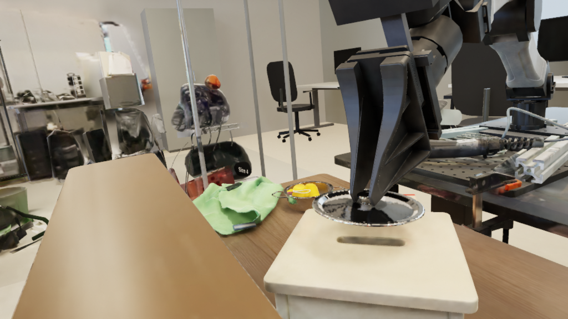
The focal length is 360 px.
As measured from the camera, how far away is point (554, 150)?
62.6 cm

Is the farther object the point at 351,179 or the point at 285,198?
the point at 285,198

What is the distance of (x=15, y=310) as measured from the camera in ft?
0.78

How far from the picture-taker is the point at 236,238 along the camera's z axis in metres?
0.60

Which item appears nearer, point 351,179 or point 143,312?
point 143,312

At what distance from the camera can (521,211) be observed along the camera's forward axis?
0.52m

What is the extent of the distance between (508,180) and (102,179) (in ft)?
2.13

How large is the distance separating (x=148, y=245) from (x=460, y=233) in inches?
17.77

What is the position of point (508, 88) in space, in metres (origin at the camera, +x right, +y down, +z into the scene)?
(0.485, -0.153, 0.768)

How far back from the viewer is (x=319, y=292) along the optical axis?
0.846 feet

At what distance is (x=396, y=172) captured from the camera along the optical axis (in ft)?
1.07

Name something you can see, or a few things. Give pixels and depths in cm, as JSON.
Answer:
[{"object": "grey cable", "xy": [560, 125], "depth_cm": 62.4}, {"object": "silver pot lid", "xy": [393, 207], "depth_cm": 31.3}]

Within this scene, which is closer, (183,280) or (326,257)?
(183,280)

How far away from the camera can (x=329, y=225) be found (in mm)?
359

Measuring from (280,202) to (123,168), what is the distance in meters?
0.30

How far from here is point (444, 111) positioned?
2.987ft

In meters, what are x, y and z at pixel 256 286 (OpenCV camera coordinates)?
(-0.018, 0.085, 0.237)

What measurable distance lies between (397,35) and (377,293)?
0.23 metres
